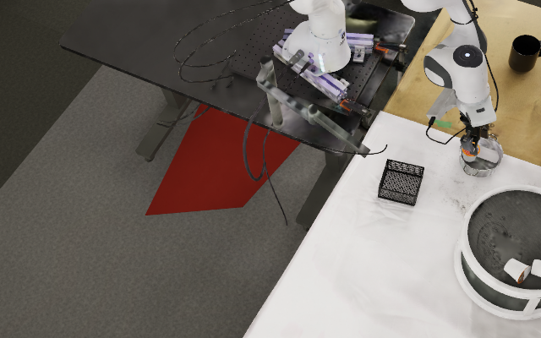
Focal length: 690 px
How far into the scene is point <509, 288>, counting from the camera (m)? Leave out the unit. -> 1.64
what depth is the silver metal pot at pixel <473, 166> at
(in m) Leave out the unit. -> 2.02
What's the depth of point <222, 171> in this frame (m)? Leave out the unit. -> 2.97
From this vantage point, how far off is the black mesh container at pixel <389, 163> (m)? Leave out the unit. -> 2.02
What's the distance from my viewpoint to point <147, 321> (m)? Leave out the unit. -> 2.68
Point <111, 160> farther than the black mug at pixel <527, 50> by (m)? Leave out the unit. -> 0.91
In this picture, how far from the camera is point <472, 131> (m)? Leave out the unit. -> 1.85
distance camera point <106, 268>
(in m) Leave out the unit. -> 2.82
